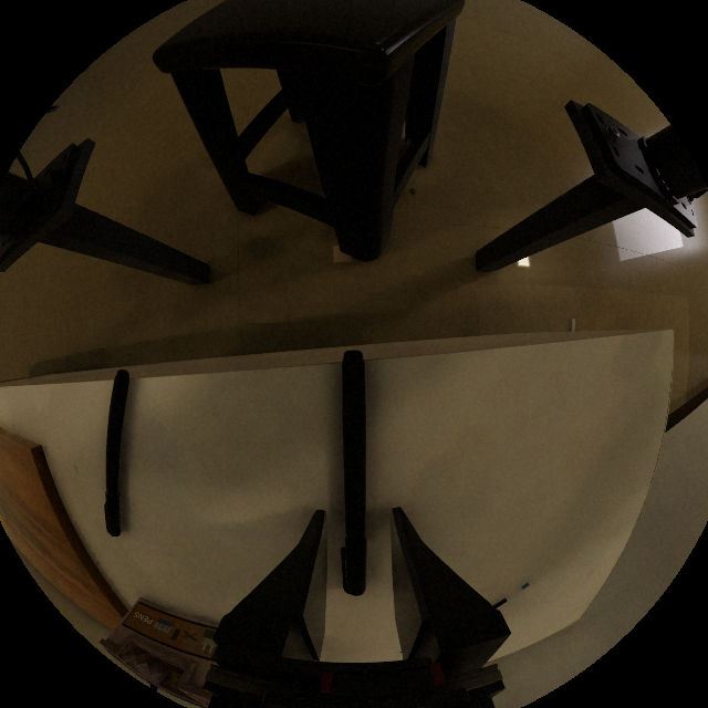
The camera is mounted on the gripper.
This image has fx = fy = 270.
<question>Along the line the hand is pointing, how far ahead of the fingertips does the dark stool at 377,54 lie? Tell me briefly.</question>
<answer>1.0 cm or so.</answer>
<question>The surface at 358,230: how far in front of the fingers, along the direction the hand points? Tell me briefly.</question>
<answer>The surface at 358,230: 30.3 cm.</answer>
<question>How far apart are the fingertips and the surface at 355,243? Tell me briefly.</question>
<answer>The gap is 43.9 cm.</answer>
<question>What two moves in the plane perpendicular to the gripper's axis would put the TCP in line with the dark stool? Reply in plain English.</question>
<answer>1.4 cm right and 29.8 cm up to line up with the dark stool.</answer>
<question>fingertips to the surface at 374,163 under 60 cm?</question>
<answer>yes</answer>
